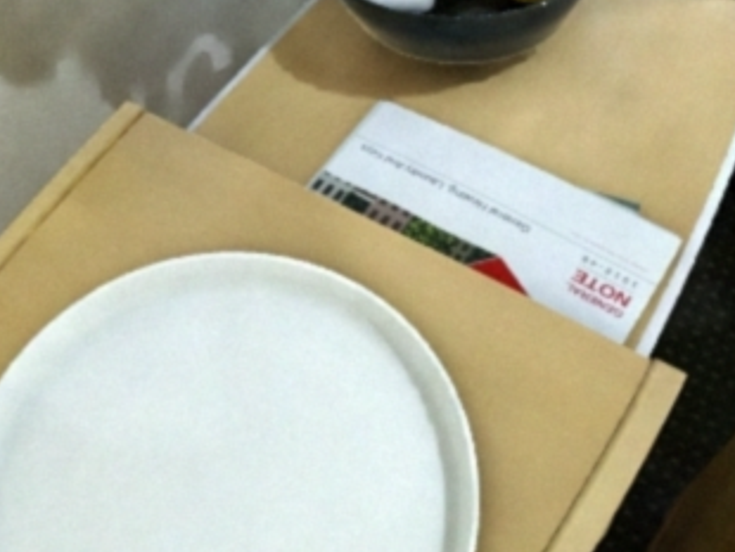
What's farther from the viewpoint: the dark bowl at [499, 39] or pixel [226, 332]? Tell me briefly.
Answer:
The dark bowl at [499, 39] is deeper.
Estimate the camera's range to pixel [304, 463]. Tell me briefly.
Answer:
0.340m or so.
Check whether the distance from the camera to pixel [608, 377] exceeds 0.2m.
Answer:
yes
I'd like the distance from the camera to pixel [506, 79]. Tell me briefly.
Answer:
The camera is 0.496m from pixel [506, 79].
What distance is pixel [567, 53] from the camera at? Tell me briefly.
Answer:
Close to 0.500m.
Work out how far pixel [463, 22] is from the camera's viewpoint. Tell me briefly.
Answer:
0.437m from the camera.
